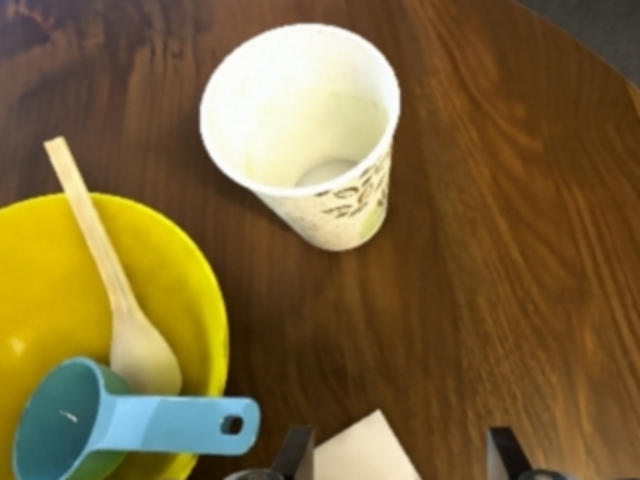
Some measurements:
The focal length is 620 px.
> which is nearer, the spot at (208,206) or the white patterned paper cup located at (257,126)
white patterned paper cup located at (257,126)
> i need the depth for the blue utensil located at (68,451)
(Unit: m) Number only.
0.343
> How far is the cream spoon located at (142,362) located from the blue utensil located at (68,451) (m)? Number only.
0.061
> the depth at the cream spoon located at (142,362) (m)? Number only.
0.332
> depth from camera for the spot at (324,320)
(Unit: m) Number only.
0.353
